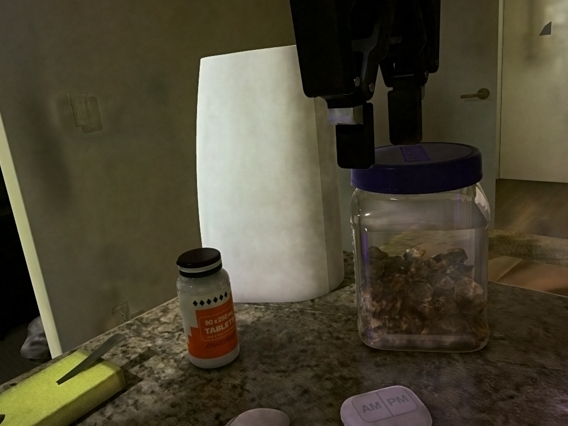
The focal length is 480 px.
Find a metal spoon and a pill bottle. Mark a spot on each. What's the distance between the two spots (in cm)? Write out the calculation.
Metal spoon: pixel (89, 360), depth ≈ 43.9 cm
Pill bottle: pixel (206, 348), depth ≈ 43.7 cm
Offset across the image ≈ 10.9 cm
Depth offset = 43.9 - 43.7 = 0.2 cm
Straight-line distance = √(offset across the image² + depth offset²) = √(10.9² + 0.2²) = 10.9 cm
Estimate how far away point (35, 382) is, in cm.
42.2
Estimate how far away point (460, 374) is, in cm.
39.6
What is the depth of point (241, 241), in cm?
53.9
